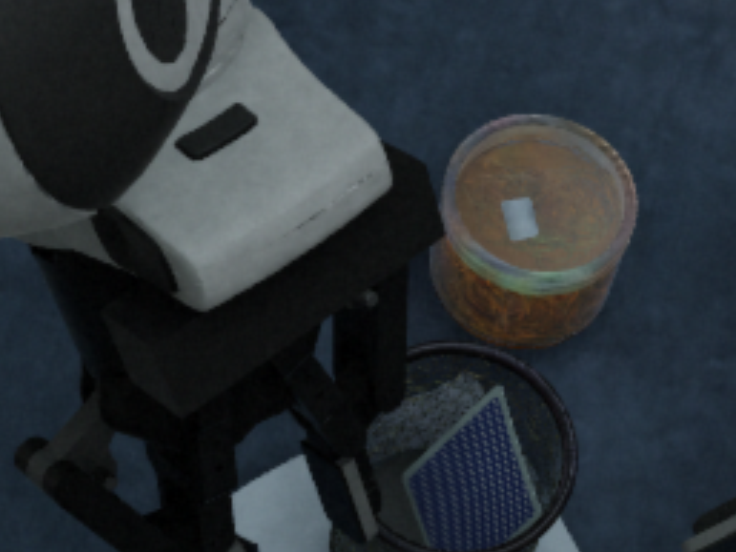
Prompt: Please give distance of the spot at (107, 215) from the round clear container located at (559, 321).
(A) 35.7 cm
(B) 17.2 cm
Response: (A)

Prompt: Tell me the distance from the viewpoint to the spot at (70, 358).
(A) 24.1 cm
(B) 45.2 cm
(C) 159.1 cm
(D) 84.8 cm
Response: (D)

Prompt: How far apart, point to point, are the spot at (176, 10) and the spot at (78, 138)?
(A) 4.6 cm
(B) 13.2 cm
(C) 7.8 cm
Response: (A)

